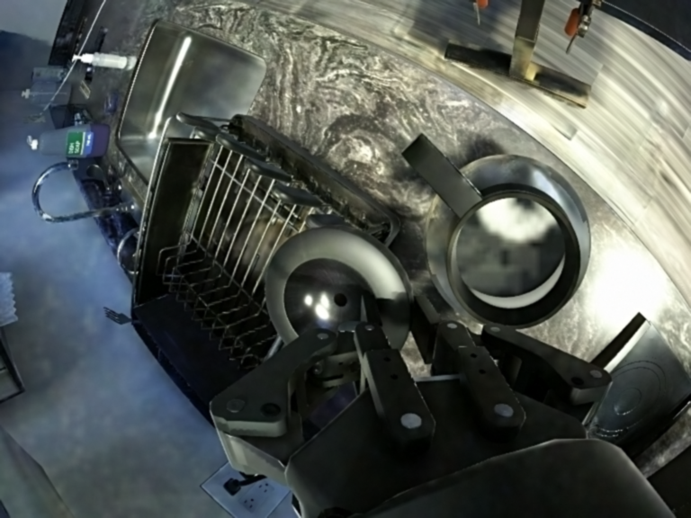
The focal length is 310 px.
To grasp the steel pot at (514, 272), the jaws have to slide right.
The black dish rack at (298, 193) is located 0.165 m from the end effector's fingertips.
Projected onto the approach axis, the distance from the fingertips to the steel pot at (514, 272) comes to 0.148 m.
